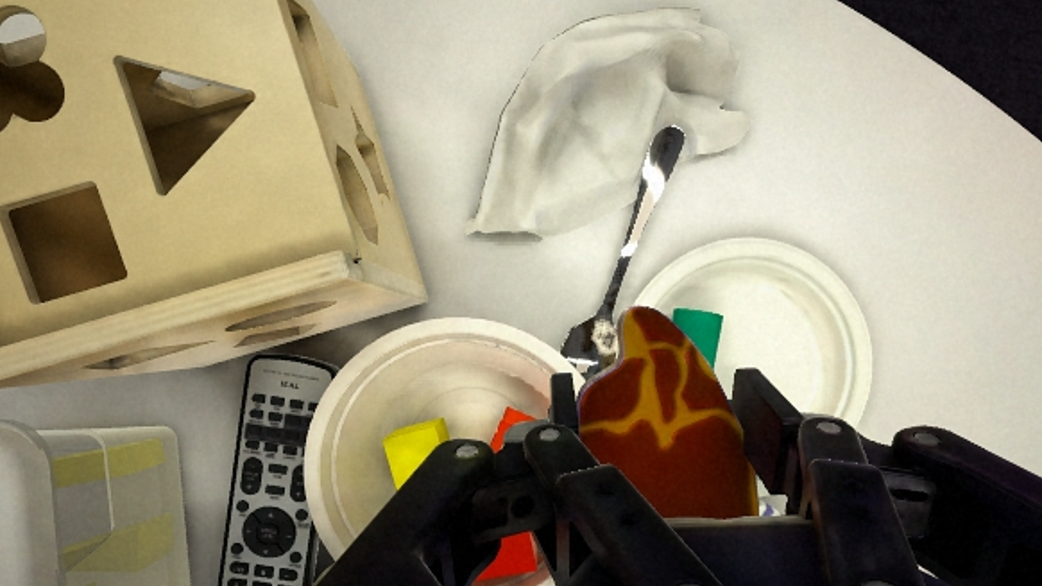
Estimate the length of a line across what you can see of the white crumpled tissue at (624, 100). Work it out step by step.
True span ≈ 15.1 cm
Edge pixels: (485, 178), (733, 41)
Span in pixels = sqrt((733 - 485)^2 + (178 - 41)^2) = 283 px
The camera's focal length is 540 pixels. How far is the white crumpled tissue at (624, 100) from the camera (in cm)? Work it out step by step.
Depth = focal length * true span / span in pixels = 540 * 15.1 / 283 = 28.8 cm
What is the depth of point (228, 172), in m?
0.189
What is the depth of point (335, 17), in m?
0.309
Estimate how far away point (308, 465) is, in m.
0.267
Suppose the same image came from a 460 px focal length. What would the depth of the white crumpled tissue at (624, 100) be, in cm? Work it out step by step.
Depth = focal length * true span / span in pixels = 460 * 15.1 / 283 = 24.5 cm
